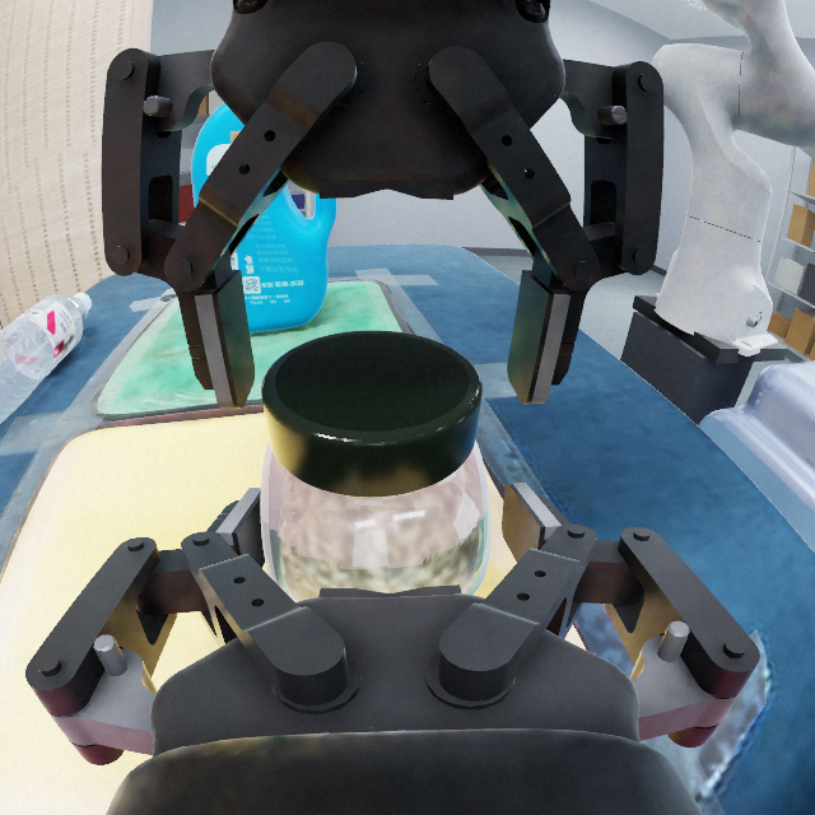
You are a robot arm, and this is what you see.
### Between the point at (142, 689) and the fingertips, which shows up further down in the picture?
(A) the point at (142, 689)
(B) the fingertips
(A)

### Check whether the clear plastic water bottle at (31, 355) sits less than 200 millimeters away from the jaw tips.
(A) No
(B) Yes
(A)

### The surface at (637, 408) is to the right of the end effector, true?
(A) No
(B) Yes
(B)

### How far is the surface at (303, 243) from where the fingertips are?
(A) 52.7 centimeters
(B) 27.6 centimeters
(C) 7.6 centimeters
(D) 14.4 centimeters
(B)

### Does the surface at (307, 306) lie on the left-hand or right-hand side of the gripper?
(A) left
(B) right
(A)

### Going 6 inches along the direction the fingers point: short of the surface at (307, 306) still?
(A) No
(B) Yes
(B)

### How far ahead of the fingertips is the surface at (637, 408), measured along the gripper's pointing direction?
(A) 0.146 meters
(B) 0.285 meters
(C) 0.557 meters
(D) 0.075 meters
(A)

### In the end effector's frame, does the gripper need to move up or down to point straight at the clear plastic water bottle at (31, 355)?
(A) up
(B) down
(A)

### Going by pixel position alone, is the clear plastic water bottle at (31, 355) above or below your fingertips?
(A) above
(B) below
(A)

